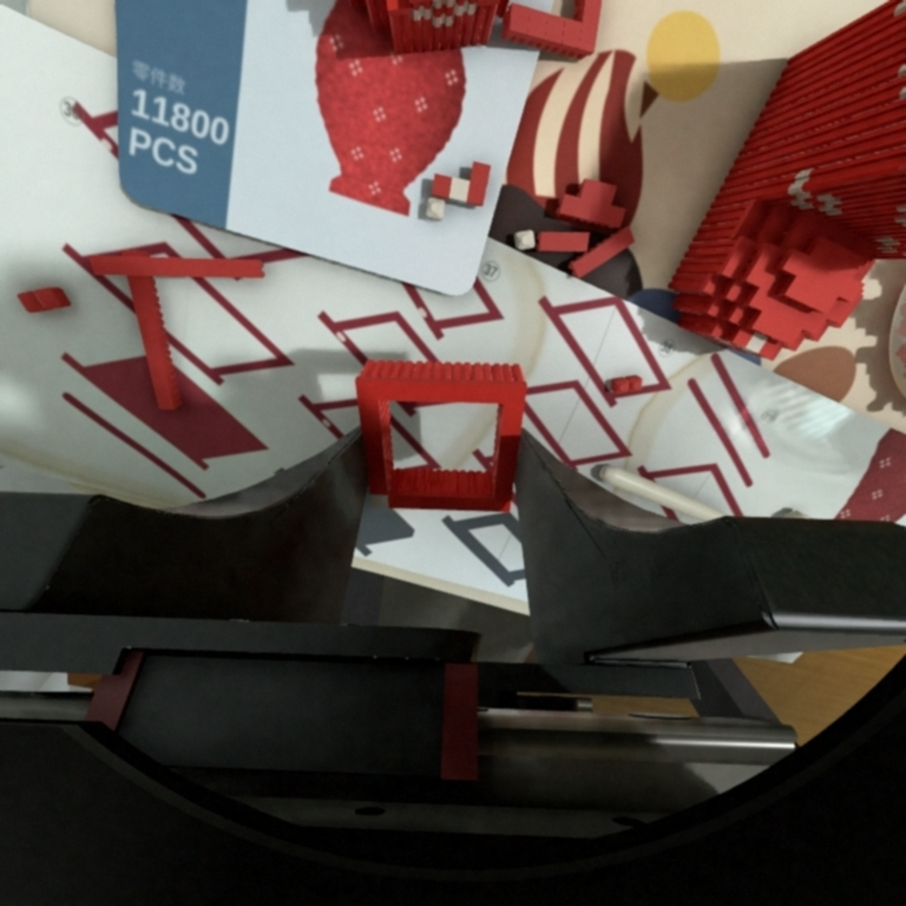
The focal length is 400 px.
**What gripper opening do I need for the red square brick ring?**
5.5 centimeters

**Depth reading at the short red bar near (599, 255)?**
17.7 centimeters

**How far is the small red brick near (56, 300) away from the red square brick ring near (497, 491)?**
20.5 centimeters

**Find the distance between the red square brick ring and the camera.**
15.3 centimeters

